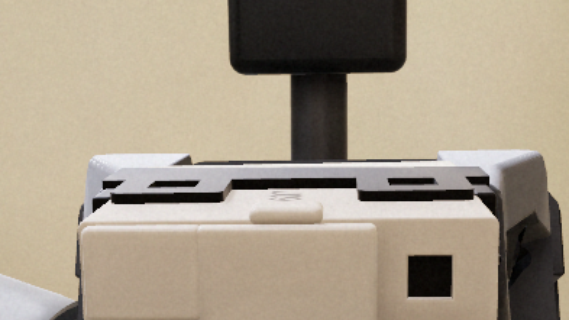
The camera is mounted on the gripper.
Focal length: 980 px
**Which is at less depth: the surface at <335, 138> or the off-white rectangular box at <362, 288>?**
off-white rectangular box at <362, 288>

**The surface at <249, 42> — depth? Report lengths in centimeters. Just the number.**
22.9

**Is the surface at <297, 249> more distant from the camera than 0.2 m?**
No

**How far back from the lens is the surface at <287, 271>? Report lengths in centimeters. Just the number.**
9.1

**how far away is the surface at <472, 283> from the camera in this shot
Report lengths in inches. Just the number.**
3.6

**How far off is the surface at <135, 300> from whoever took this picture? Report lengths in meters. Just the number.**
0.092

